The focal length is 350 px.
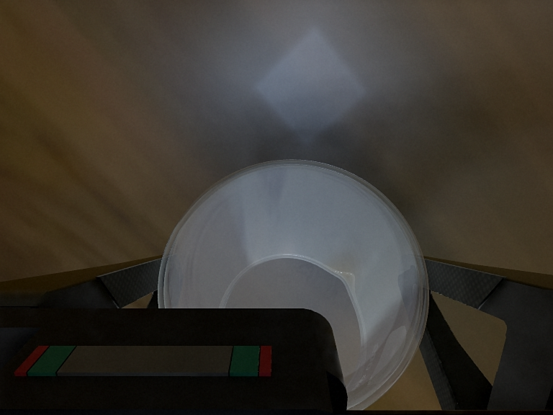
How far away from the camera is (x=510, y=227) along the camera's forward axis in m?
0.214

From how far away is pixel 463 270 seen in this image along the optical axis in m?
0.094

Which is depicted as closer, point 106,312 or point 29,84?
point 106,312

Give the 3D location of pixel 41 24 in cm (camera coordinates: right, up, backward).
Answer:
(-13.6, 10.5, -20.2)

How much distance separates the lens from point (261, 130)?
210 mm

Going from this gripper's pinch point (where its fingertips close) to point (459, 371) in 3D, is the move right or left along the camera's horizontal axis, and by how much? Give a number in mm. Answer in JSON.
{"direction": "right", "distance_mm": 49}

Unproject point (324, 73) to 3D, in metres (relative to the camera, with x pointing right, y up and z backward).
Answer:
(0.027, 0.074, -0.194)

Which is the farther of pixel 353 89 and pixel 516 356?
pixel 353 89

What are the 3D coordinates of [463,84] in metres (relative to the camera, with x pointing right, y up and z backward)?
(0.100, 0.066, -0.188)

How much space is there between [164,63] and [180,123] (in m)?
0.035

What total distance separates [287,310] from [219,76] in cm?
17.4

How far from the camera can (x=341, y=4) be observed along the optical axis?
7.11 inches

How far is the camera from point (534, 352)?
0.071 meters

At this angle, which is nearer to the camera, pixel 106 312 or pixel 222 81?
pixel 106 312

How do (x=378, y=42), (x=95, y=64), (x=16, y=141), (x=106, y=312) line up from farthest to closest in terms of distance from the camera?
(x=16, y=141) → (x=95, y=64) → (x=378, y=42) → (x=106, y=312)

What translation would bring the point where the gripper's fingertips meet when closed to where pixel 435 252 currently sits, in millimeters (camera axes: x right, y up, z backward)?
(98, -4, -86)

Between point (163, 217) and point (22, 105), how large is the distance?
0.111 meters

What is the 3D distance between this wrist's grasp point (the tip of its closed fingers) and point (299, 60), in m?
0.119

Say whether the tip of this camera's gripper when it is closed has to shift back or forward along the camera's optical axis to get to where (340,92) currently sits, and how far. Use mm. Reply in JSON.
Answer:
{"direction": "forward", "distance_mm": 57}

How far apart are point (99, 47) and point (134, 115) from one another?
0.041 m

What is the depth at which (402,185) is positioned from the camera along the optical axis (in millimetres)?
213

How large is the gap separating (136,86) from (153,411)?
206mm

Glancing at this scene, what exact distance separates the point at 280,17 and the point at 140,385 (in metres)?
0.189

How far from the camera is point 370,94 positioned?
195 millimetres

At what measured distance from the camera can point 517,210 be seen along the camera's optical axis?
0.210m

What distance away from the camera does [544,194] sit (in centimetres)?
20.5

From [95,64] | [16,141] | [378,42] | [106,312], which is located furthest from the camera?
[16,141]
